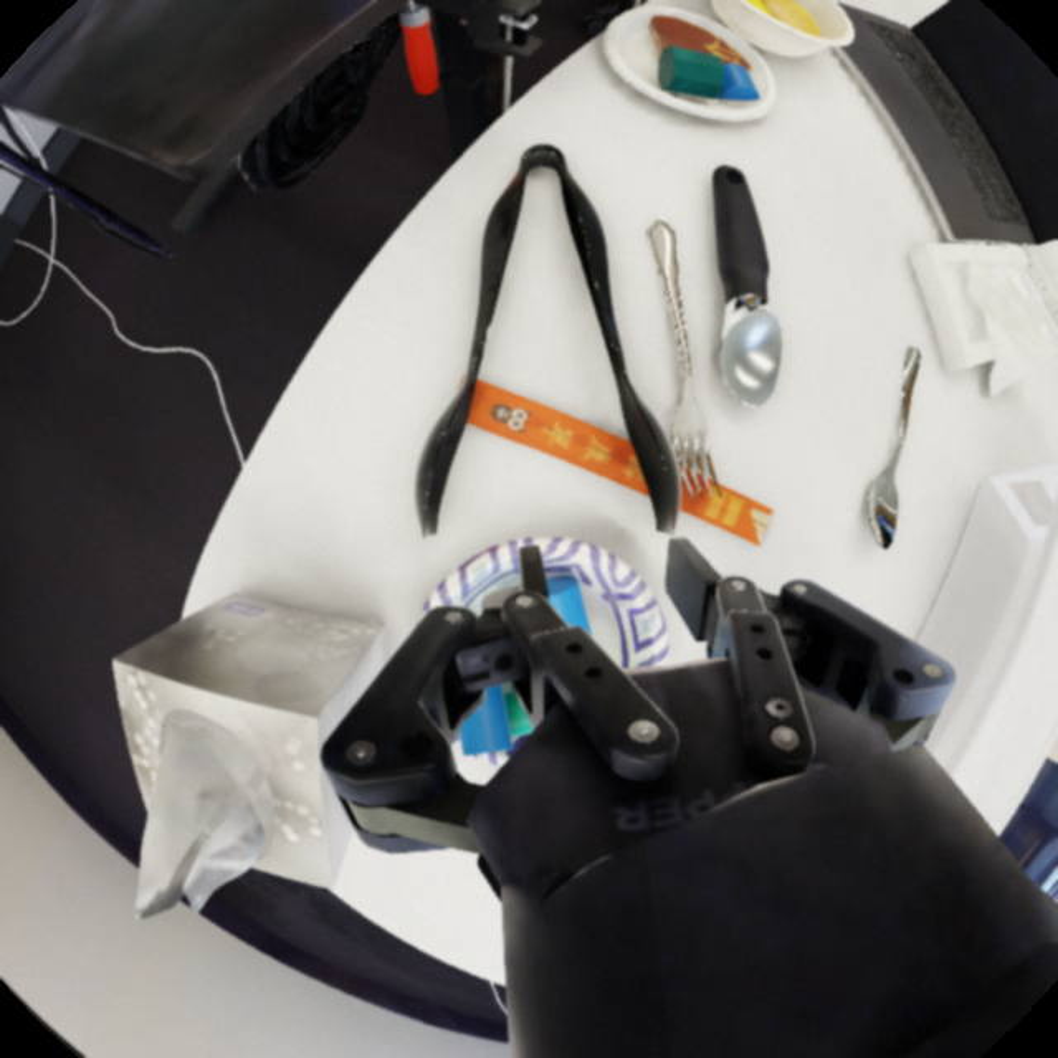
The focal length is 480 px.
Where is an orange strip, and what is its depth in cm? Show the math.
Pixel: (521, 410)
Endpoints: (472, 400), (639, 468)
Span in pixels = sqrt((639 - 472)^2 + (468 - 400)^2) = 180 px
True span: about 10.9 cm
Depth = focal length * true span / span in pixels = 480 * 10.9 / 180 = 29.1 cm
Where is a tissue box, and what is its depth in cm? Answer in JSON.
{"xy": [252, 663], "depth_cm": 19.8}
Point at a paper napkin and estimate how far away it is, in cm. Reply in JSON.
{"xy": [1020, 347], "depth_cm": 26.2}
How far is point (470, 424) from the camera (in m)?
0.280
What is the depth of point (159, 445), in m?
0.972
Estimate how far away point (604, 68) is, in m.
0.250
